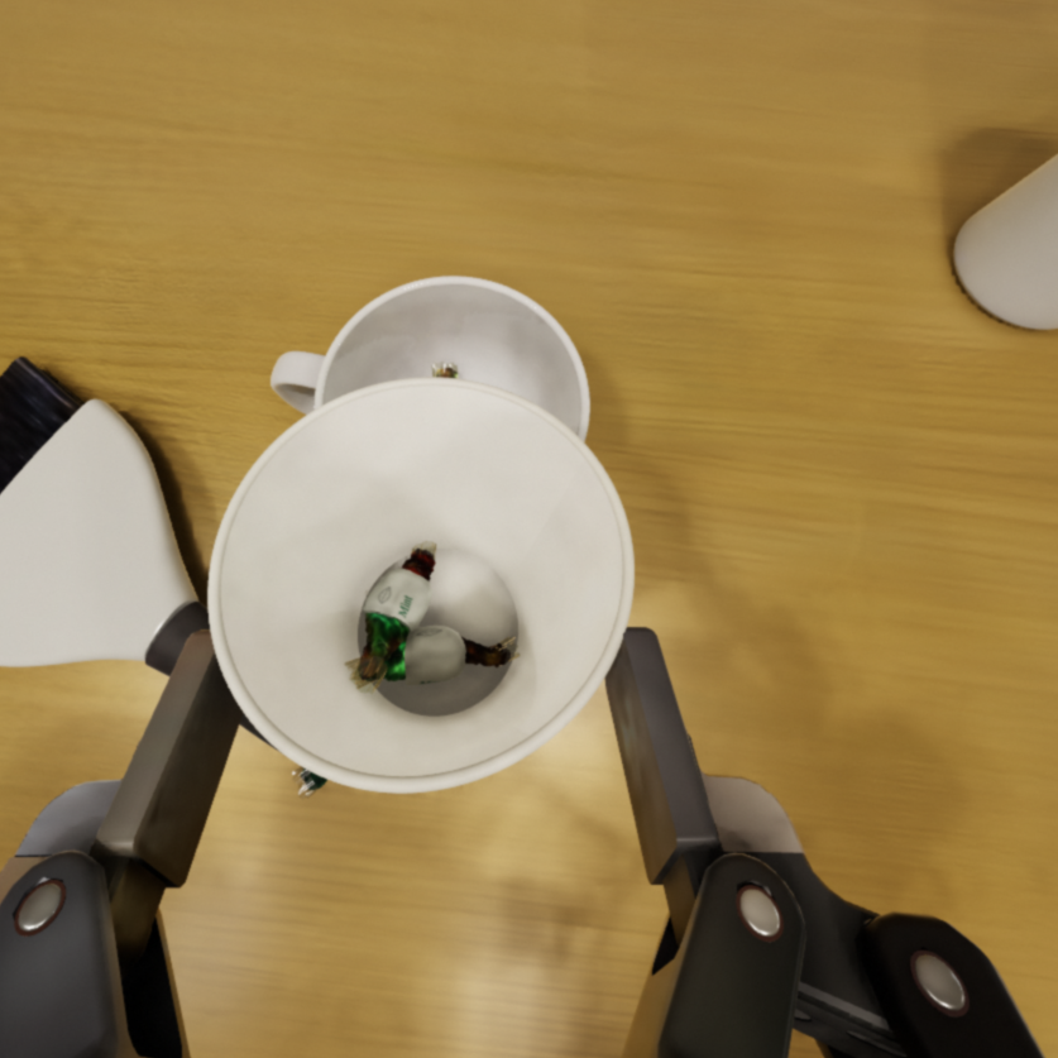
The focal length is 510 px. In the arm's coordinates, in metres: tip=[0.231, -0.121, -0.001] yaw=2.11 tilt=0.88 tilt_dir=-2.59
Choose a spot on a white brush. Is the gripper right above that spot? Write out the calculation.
White brush: at (27, 550)
Where the gripper would land: (448, 596)
Offset right in the picture ≈ -0.219 m
Offset up in the picture ≈ 0.020 m
Picture right, in the arm's axes = (cos(yaw), sin(yaw)) = (cos(2.11), sin(2.11)) = (-0.513, 0.858)
Picture up, in the arm's axes = (-sin(yaw), cos(yaw)) = (-0.858, -0.513)
Move = offset right × picture right + offset up × picture up = -0.219 × (-0.513, 0.858) + 0.020 × (-0.858, -0.513) = (0.095, -0.198) m
Goal = tip + move = (0.231, -0.121) + (0.095, -0.198) = (0.326, -0.319) m
Length of the move = √(0.095² + (-0.198)²) = 0.220 m
Lined up (within 0.02 m)? 0.220 ≥ 0.02, so no
